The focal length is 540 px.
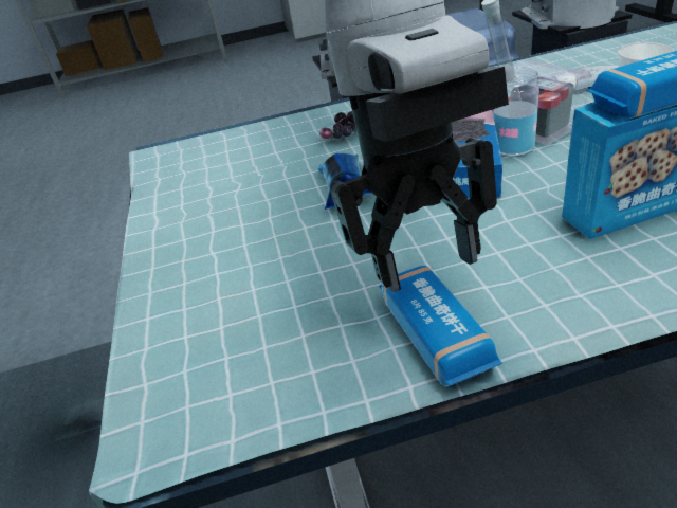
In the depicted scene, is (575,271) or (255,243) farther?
(255,243)

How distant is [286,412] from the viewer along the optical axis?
46.1 centimetres

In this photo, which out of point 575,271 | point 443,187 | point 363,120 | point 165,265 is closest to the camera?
point 363,120

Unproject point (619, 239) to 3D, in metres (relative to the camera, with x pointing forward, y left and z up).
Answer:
(0.583, -0.306, 0.016)

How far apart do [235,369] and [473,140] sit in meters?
0.301

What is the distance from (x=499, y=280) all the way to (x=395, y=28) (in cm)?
30.1

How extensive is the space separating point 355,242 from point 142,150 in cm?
67.3

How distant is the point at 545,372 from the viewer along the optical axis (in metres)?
0.463

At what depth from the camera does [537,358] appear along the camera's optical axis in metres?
0.470

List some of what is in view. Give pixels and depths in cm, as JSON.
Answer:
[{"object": "biscuit packet", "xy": [460, 359], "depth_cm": 44.2}, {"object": "blue cookie box", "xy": [603, 198], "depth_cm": 55.9}]

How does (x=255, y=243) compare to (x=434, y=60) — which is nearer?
(x=434, y=60)

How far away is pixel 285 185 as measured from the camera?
788 millimetres

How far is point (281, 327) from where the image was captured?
548 millimetres

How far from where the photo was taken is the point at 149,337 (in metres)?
0.568

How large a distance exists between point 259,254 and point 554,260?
0.340 meters

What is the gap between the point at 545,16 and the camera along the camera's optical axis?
1.204 meters

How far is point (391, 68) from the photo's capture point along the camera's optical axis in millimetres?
332

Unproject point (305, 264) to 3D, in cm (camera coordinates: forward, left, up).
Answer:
(63.0, 3.9, -1.2)
